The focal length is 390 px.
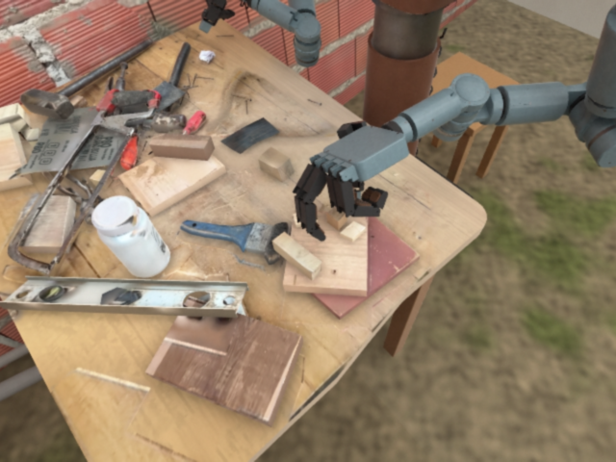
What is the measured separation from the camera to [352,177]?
0.527m

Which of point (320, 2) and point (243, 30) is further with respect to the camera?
point (320, 2)

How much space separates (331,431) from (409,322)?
433 mm

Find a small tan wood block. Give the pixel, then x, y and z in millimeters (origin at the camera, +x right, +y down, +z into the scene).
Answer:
(283, 166), at (-48, -128, 774)

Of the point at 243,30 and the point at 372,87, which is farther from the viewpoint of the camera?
the point at 243,30

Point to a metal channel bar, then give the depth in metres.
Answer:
[58, 291], 0.647 metres

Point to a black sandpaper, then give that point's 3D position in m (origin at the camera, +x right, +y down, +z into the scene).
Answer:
[232,141], at (-0.164, -0.196, 0.862)

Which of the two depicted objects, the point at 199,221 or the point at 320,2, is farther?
the point at 320,2

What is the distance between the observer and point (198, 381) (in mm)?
543

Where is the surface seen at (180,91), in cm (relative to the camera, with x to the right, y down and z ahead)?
(-29.8, -32.6, 93.0)

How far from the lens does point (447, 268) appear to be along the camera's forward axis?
1.488m

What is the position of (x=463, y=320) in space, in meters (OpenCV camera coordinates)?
(0.549, 0.318, 1.367)

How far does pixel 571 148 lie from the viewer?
1.795 meters

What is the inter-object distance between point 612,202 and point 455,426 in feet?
3.864

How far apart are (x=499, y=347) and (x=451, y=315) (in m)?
0.181

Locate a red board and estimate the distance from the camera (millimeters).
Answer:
(381, 255), 666 millimeters

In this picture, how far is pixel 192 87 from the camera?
3.222ft

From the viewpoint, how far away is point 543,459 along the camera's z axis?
1.120 m

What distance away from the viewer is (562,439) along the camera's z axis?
1.145m

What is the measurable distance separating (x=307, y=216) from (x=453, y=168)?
3.456ft

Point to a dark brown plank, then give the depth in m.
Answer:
(236, 368), 0.550 m

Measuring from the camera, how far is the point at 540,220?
1582 millimetres
